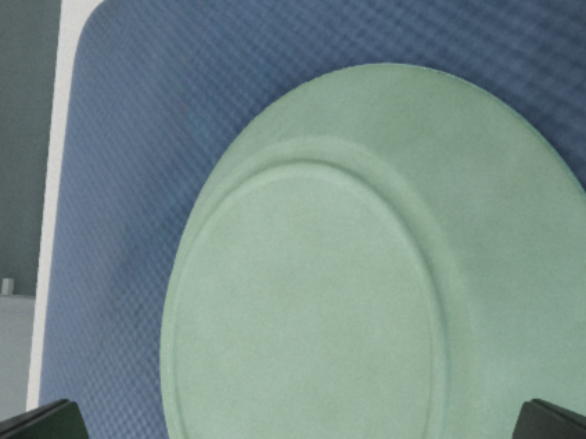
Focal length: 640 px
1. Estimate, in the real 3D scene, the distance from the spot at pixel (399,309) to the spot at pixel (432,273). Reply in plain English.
approx 14 mm
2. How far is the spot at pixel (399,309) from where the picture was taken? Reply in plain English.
172 mm or so.
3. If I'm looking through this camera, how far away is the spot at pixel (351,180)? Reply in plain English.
188 mm.
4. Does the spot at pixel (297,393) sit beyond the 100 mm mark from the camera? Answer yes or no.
yes
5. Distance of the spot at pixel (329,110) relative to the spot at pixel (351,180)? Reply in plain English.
34 mm
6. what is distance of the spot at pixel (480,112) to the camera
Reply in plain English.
I'd estimate 181 mm.
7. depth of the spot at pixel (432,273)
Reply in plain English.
It's 166 mm away.
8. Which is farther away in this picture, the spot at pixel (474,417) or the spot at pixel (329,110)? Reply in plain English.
The spot at pixel (329,110) is deeper.
